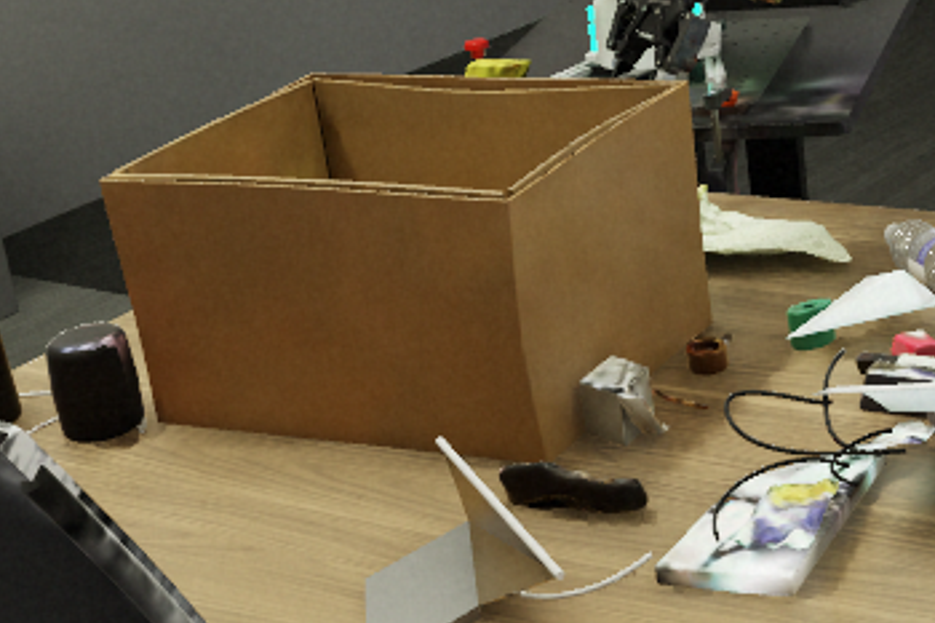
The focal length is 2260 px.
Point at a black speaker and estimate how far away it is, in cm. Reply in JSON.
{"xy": [105, 397], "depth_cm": 223.8}
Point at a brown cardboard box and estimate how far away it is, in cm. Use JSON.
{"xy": [498, 308], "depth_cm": 204.1}
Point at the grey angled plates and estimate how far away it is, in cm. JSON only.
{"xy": [444, 570], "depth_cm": 189.2}
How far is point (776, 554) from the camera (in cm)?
183.9
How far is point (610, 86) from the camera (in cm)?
231.6
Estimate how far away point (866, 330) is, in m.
2.323
